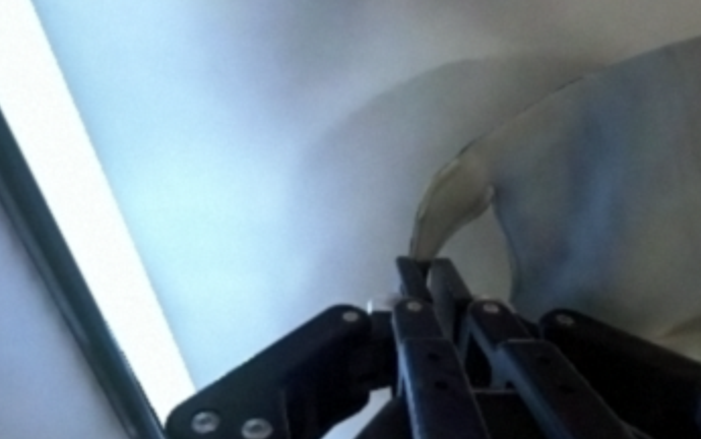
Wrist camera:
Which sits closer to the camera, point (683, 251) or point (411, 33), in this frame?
point (683, 251)
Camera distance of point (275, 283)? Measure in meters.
0.250
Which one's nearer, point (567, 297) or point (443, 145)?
point (567, 297)
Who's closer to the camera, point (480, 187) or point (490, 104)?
point (480, 187)
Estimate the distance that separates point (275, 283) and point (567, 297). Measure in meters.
0.161
